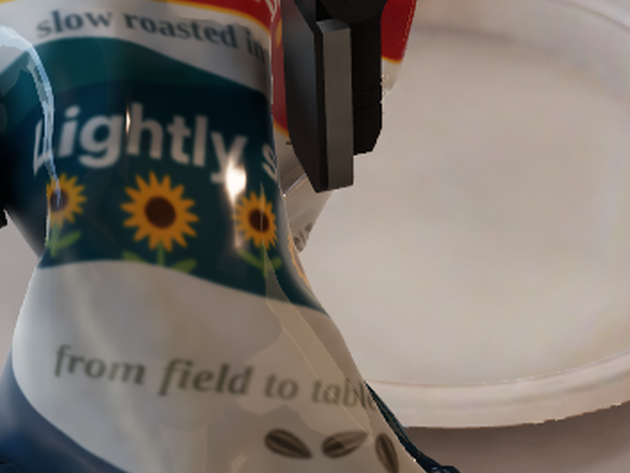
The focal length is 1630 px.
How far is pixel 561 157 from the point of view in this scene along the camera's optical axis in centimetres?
51.0

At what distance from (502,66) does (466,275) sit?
103 mm

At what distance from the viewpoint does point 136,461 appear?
0.895ft

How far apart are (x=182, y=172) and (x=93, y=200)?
18 millimetres

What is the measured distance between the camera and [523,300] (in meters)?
0.46

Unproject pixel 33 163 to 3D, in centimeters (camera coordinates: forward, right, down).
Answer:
(28.0, -4.9, -1.3)

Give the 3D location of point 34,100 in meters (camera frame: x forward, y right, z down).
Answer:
(0.284, -0.049, -0.024)

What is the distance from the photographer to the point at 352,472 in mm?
287

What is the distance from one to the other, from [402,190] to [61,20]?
21.8 cm

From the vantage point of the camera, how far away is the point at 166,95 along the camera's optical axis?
28.7cm

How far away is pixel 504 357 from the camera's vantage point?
44.8 cm

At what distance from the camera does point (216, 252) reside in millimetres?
278

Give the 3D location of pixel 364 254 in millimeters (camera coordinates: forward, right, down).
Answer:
(475, 14, 5)

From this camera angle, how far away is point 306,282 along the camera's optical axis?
0.30m

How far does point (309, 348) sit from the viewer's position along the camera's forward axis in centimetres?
28.2
